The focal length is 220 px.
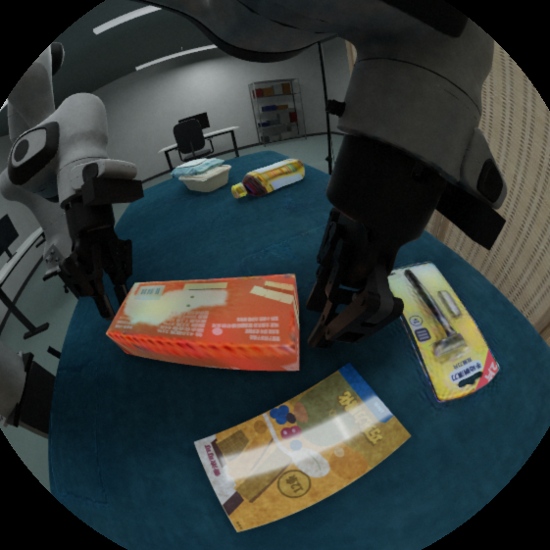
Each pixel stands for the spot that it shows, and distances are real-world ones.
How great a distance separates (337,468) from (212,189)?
690 millimetres

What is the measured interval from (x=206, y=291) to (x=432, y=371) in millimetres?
257

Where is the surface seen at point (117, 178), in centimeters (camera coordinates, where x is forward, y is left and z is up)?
(19.9, 19.3, 11.5)

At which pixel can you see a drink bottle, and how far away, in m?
(275, 175), 0.504 m

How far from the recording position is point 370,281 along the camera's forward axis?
12.0cm

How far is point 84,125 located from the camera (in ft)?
0.529

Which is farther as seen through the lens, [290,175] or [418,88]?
[290,175]

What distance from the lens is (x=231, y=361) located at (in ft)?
0.653

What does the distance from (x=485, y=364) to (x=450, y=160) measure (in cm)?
22.5

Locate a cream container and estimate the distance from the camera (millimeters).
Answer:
[201, 186], 607 millimeters

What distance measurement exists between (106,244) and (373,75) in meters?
0.338

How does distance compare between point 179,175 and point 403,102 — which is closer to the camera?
point 403,102

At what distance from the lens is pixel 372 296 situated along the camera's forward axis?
0.343 feet

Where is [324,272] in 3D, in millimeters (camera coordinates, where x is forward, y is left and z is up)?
(200, -46, 3)

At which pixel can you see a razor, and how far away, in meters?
(441,312), 0.194 meters

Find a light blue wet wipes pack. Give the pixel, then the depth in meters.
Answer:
(208, 166), 0.621 meters

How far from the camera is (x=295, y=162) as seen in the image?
529mm

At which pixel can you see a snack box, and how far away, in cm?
[260, 492], 10.3 cm

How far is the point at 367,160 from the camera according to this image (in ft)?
0.318

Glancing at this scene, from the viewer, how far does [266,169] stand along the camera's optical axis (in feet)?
1.649

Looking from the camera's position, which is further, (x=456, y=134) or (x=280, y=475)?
(x=280, y=475)

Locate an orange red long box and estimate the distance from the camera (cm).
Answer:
(256, 318), 19.9 cm

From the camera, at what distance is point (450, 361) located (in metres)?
0.166
